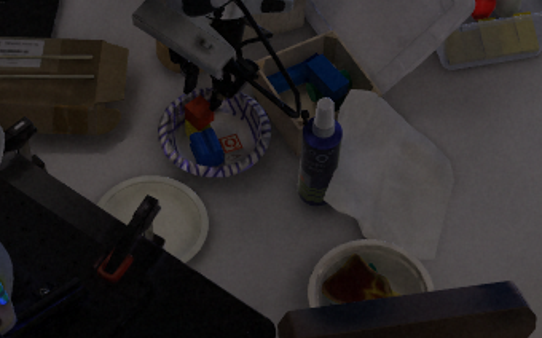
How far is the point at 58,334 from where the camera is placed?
1.383 meters

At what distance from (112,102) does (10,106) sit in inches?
5.74

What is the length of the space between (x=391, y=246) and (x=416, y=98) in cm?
29.3

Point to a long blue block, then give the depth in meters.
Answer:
(332,83), 1.712 meters

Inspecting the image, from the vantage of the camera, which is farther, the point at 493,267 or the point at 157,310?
the point at 493,267

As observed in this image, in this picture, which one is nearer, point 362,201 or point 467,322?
point 467,322

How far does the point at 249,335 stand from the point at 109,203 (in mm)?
341

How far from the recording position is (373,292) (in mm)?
1542

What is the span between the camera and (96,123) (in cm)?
169.5

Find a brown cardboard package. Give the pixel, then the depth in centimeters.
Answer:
[47, 101], 169.5 centimeters

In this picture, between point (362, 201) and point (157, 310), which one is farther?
point (362, 201)

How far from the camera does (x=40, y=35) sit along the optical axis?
5.933ft

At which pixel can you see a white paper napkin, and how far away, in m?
(415, 196), 1.684 m

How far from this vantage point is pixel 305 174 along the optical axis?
162.1cm

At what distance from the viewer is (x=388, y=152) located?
5.590 feet

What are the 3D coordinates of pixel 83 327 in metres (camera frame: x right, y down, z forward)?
(-0.207, 0.175, 1.388)

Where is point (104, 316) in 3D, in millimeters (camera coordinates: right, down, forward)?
(-185, 164, 1397)

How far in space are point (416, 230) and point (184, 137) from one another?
34.3 centimetres

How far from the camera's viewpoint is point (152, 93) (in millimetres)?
1771

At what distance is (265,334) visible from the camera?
140.5 cm
